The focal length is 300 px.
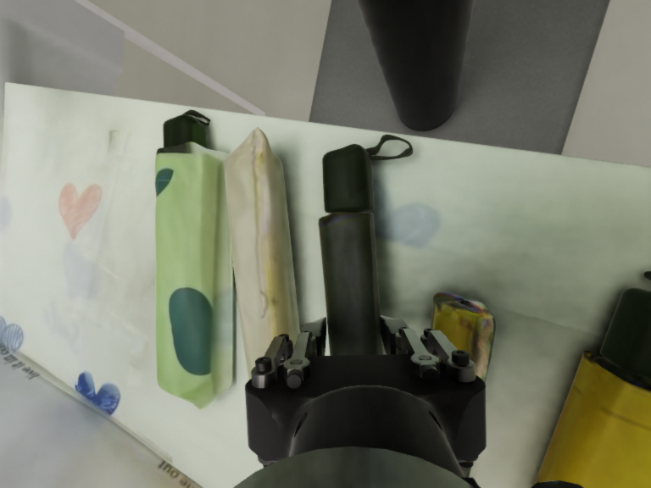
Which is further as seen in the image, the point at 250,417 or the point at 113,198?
the point at 113,198

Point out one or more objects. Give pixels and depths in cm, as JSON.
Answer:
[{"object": "black umbrella", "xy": [349, 335], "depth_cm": 20.8}, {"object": "cream sleeve", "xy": [267, 288], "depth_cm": 23.2}, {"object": "dotted green sleeve", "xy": [189, 294], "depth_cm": 27.0}]

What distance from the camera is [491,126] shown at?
62.7cm

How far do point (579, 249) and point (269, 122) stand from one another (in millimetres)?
260

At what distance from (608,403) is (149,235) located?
1.340ft

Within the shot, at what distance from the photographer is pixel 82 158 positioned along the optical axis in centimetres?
36.8

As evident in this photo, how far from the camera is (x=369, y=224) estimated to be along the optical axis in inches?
8.14

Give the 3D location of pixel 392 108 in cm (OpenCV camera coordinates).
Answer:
(15.6, -31.4, 69.3)

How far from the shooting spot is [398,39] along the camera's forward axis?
1.107 ft

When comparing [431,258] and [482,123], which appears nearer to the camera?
[431,258]

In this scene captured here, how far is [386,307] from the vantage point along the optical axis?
24.8 centimetres

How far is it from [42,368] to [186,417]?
0.266 meters

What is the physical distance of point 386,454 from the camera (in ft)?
0.150

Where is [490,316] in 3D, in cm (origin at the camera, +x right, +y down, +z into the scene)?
(10.5, 4.6, 18.9)

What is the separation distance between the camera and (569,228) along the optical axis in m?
0.201

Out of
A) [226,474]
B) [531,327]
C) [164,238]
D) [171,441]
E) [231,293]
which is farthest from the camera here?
[171,441]

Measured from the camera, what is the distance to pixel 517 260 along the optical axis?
21.3 cm

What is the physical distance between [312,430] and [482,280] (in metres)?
0.187
